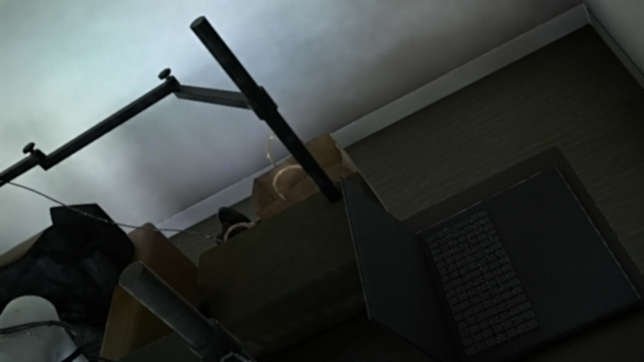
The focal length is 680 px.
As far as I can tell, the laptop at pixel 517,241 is 4 ft from the camera.
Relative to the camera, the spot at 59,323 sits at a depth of 4 ft.
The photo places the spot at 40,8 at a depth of 8 ft.
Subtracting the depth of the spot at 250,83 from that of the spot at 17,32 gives 5 ft.
